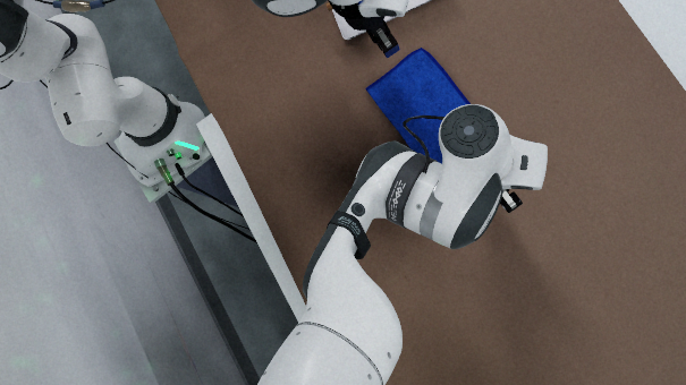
Length of the straight line joining the surface at (327, 169) and the surface at (501, 213)?
A. 218 mm
B. 577 mm
C. 354 mm
D. 938 mm
Answer: C.
How far into the scene is the surface at (526, 123), counting from the camera?
A. 1080 mm
B. 515 mm
C. 246 mm
D. 117 mm
Answer: A.
Report the depth value at the surface at (555, 317).
A. 1471 mm
B. 689 mm
C. 1007 mm
D. 2150 mm
Answer: C.
How far apart are the surface at (555, 317) and the surface at (644, 231) in real space, point to point?
A. 421 mm
B. 1627 mm
C. 828 mm
D. 214 mm
Answer: D.
From where this photo was taken, how far away is the surface at (279, 361)?
A. 299 mm
B. 1066 mm
C. 564 mm
Answer: C.
Tell me if the surface at (536, 70) is beyond 2100 mm from the camera.
A. Yes
B. No
Answer: B.
Can you see whether the surface at (327, 169) or the surface at (644, 231) is farther from the camera?
A. the surface at (644, 231)
B. the surface at (327, 169)
Answer: B.
Checking: how far is the surface at (501, 213) from my camera right now?
A. 256 mm
B. 1065 mm
C. 523 mm
Answer: B.
